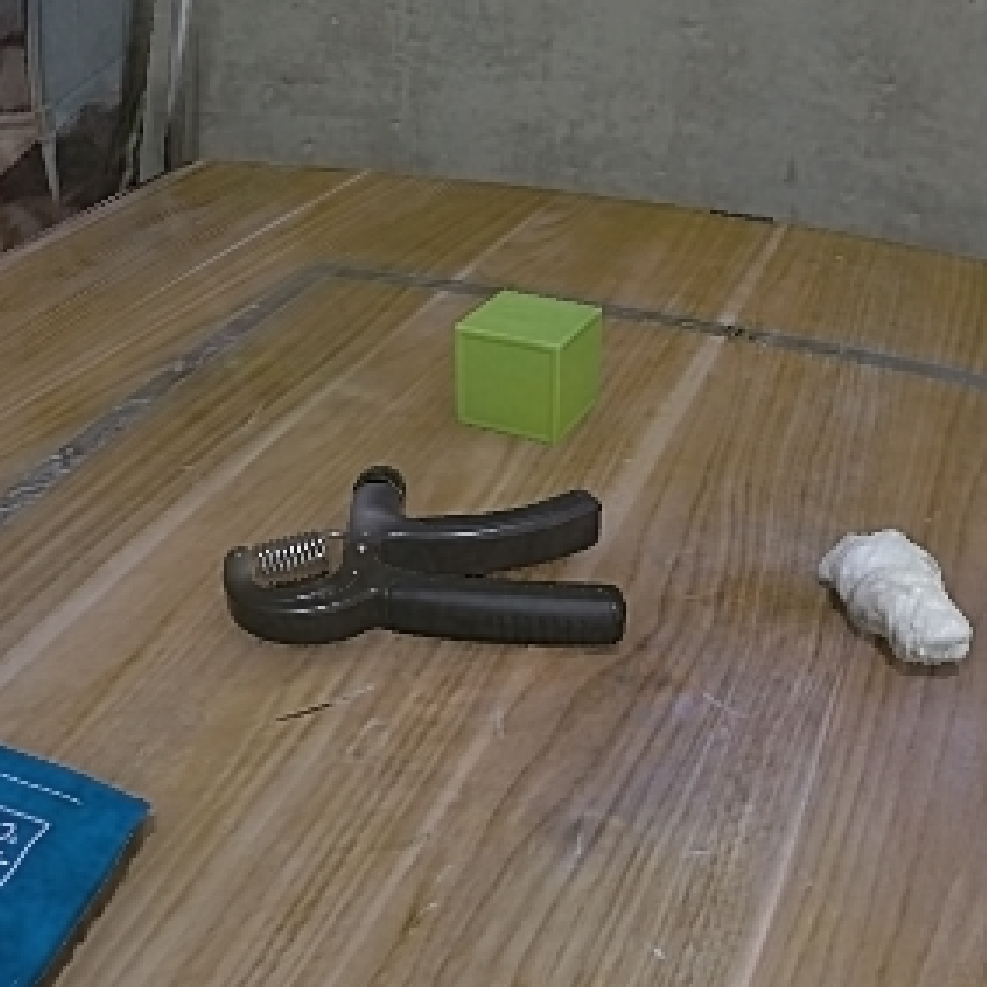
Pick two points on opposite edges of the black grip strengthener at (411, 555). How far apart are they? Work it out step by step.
Physical size ~ 13.3 cm
Edge pixels: (227, 553), (562, 557)
Size in pixels = sqrt((562 - 227)**2 + (557 - 553)**2) = 335 px
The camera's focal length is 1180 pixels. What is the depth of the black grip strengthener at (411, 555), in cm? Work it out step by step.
Distance from the camera = focal length * physical size / size in pixels = 1180 * 13.3 / 335 = 46.8 cm
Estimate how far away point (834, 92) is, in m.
0.74
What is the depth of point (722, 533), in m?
0.48
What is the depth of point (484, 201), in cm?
85.7
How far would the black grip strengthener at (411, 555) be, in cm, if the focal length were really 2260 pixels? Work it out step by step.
Distance from the camera = focal length * physical size / size in pixels = 2260 * 13.3 / 335 = 89.7 cm
